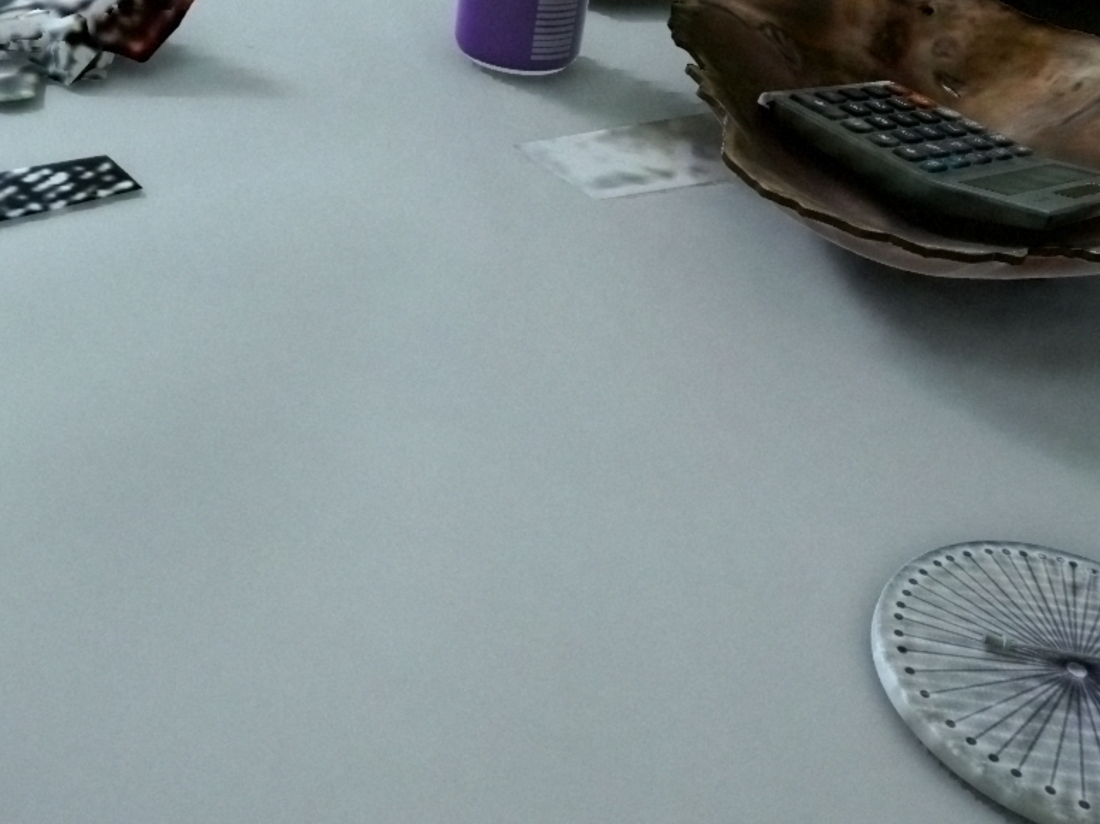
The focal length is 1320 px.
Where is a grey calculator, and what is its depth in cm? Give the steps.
Location: (953, 160)
Edges: (767, 92), (1092, 218)
Size in pixels = √((1092 − 767)² + (218 − 92)²) = 349 px
True size ≈ 14.4 cm
Distance = focal length × true size / size in pixels = 1320 × 14.4 / 349 = 54.5 cm
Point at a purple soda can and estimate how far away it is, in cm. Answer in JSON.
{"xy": [535, 12], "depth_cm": 63.7}
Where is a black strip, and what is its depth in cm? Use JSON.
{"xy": [60, 189], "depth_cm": 49.8}
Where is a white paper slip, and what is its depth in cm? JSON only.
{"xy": [672, 148], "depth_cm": 60.7}
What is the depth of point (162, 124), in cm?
56.3
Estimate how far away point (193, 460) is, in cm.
37.9
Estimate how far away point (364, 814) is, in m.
0.287
